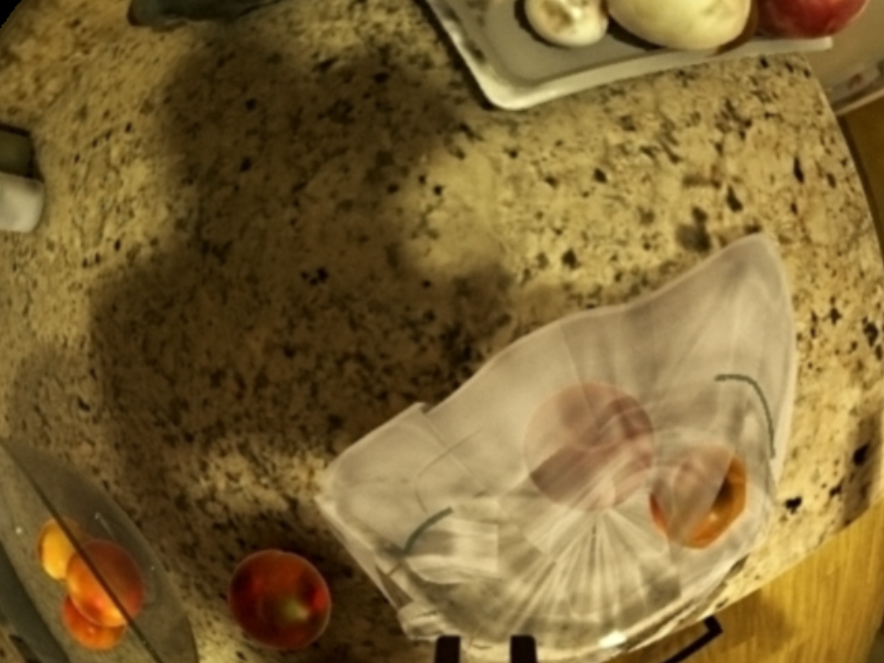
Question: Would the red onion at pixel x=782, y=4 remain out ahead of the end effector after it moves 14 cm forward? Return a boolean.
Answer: False

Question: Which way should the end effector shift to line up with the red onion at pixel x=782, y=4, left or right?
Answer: The red onion at pixel x=782, y=4? right.

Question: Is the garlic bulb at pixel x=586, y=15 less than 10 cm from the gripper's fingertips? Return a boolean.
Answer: False

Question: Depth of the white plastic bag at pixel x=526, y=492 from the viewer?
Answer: That's 15.7 cm.

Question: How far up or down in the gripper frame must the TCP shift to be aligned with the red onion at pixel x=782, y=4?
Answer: Approximately 27.6 cm up.

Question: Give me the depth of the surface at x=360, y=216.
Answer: Roughly 20.0 cm from the viewpoint.

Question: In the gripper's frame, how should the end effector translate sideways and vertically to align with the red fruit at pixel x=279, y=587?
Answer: The sideways and vertical offset from the gripper's axis to the red fruit at pixel x=279, y=587 is 11.4 cm left and 5.2 cm down.

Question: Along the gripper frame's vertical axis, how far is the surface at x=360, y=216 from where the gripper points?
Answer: The up/down offset of the surface at x=360, y=216 from the tool axis, in the gripper frame, is 14.2 cm up.

